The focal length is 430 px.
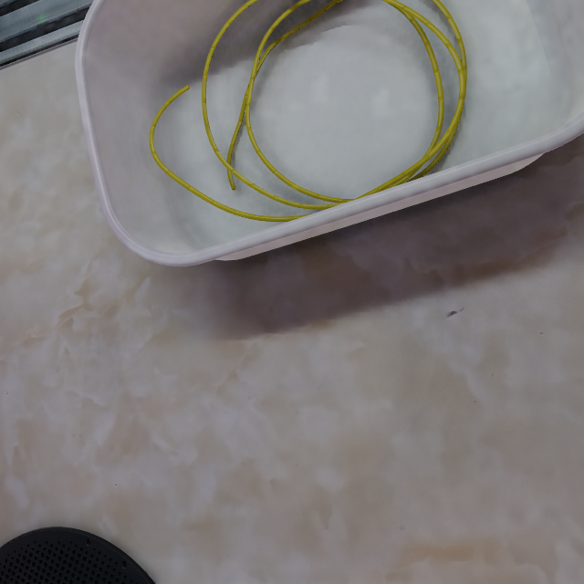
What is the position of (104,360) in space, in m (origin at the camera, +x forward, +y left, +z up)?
(0.293, 0.127, -0.047)

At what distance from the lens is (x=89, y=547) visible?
28.2 centimetres

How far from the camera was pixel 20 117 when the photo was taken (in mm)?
332

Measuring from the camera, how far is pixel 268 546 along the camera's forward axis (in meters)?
0.251

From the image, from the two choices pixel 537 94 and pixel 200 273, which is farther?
pixel 200 273

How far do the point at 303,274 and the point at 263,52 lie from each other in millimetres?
143

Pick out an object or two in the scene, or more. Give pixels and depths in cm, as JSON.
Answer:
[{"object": "yellow cable", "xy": [432, 151], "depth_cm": 21.3}]

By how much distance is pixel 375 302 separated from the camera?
0.797ft

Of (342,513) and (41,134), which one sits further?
(41,134)

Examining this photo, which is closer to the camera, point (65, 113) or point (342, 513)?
point (342, 513)

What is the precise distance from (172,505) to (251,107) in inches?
10.02

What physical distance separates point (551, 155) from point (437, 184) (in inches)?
3.68

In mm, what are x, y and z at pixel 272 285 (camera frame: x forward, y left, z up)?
(262, 12, 4)

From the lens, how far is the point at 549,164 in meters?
0.222

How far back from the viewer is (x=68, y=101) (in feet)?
1.045

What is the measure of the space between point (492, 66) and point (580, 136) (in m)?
0.058

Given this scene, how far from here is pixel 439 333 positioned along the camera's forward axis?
9.12 inches

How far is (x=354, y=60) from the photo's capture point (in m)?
0.253
